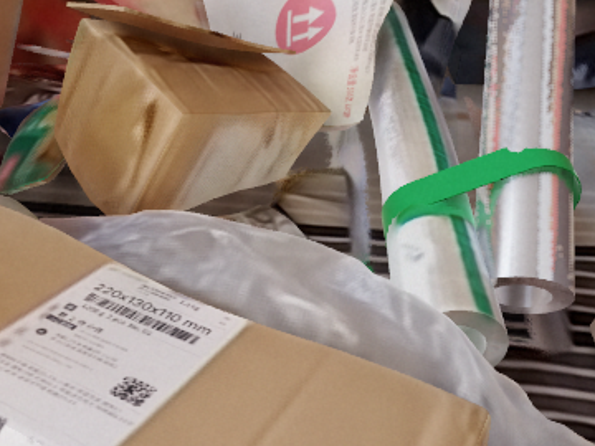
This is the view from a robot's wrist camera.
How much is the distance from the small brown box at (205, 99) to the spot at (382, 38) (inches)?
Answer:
11.4 inches.
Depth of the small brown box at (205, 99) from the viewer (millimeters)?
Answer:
411 millimeters.
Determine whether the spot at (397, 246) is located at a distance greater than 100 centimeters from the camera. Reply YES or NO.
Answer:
NO.
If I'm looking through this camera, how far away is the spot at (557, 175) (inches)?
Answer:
16.9 inches.
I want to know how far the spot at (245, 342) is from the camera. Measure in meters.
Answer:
0.275 meters.
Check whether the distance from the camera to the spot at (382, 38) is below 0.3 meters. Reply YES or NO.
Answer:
NO.
